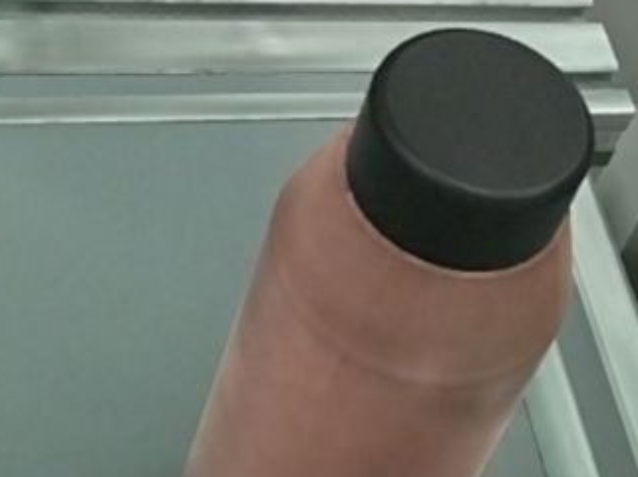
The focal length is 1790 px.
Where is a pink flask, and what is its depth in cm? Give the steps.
Location: (444, 281)
Edge pixels: (252, 270), (538, 367)
Size in the image = √((538 - 252)² + (367 - 270)²) = 302 px
Real size ≈ 5.7 cm
Depth = focal length × real size / size in the image = 1790 × 5.7 / 302 = 33.8 cm
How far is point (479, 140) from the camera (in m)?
0.310
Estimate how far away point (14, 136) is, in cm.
50.7
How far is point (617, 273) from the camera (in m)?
0.542
